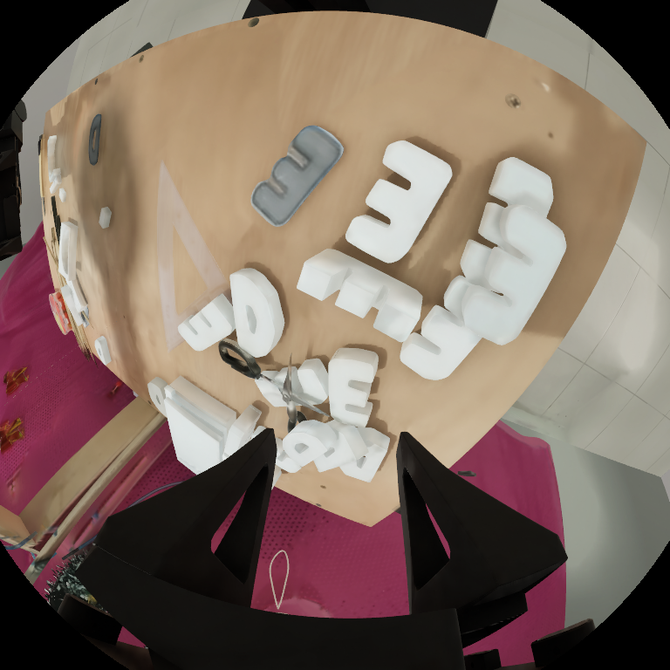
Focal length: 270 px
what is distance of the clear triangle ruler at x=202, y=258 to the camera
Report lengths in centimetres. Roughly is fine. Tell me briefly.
The depth is 19 centimetres.

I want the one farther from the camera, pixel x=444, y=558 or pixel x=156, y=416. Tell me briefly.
That would be pixel x=156, y=416.

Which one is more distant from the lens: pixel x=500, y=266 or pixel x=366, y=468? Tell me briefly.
That would be pixel x=366, y=468.

